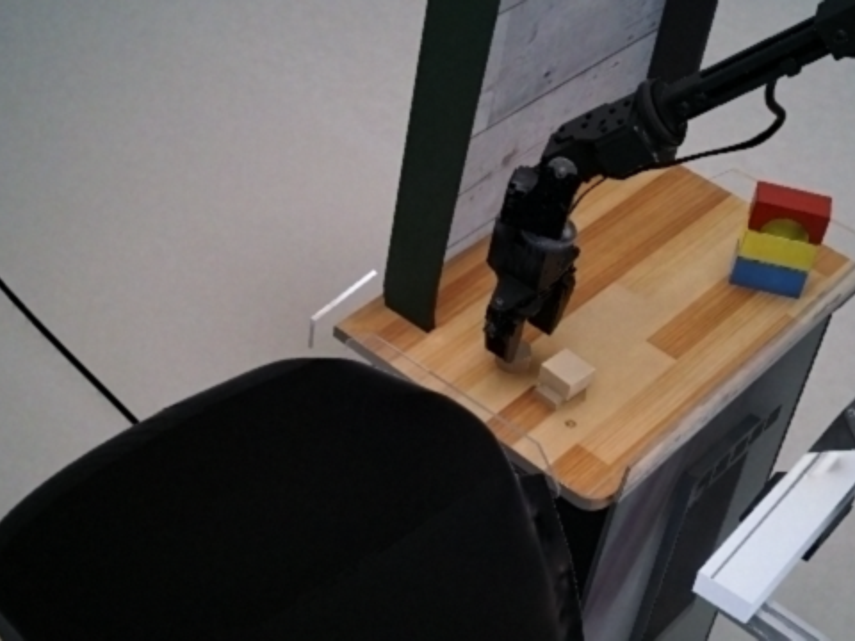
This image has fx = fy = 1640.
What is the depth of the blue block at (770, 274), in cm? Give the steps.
Physical size ~ 6.2 cm
Endpoints: (732, 260), (803, 286)
Apparent size = sqrt((803 - 732)**2 + (286 - 260)**2) = 76 px
Depth = focal length * physical size / apparent size = 1640 * 6.2 / 76 = 133.8 cm
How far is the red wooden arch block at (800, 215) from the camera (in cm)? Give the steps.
Physical size ~ 6.5 cm
Endpoints: (749, 203), (829, 222)
Apparent size = sqrt((829 - 749)**2 + (222 - 203)**2) = 82 px
Depth = focal length * physical size / apparent size = 1640 * 6.5 / 82 = 130.0 cm
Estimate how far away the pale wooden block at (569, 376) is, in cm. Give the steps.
Physical size ~ 3.6 cm
Endpoints: (547, 360), (585, 388)
Apparent size = sqrt((585 - 547)**2 + (388 - 360)**2) = 47 px
Depth = focal length * physical size / apparent size = 1640 * 3.6 / 47 = 125.6 cm
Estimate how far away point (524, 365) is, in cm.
124.2
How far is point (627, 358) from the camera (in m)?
1.274
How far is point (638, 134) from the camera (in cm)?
104.6
